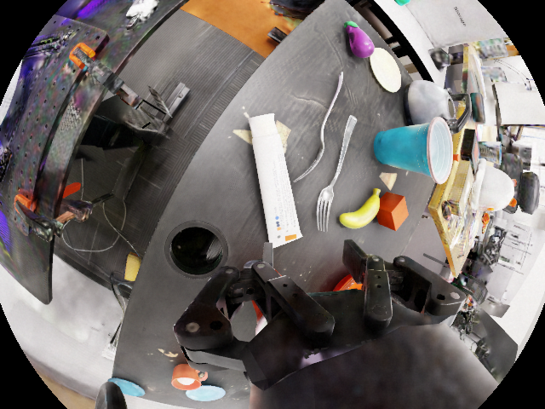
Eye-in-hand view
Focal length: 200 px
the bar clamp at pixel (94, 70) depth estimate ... 11.0 centimeters
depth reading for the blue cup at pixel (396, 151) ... 25.8 centimeters
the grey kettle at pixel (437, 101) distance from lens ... 25.2 centimeters
